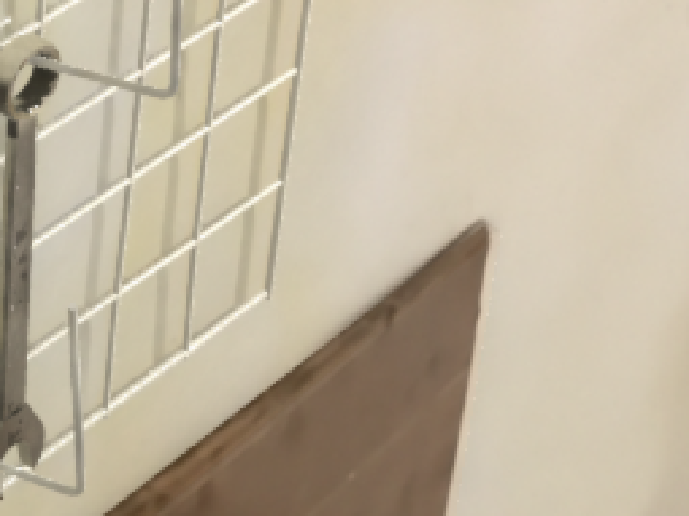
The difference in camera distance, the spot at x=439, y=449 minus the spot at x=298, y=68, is 1.1 feet.
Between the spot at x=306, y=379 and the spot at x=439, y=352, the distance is 0.4 feet.
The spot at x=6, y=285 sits 3.5 feet from the camera.
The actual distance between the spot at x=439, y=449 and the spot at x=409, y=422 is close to 0.2 feet.
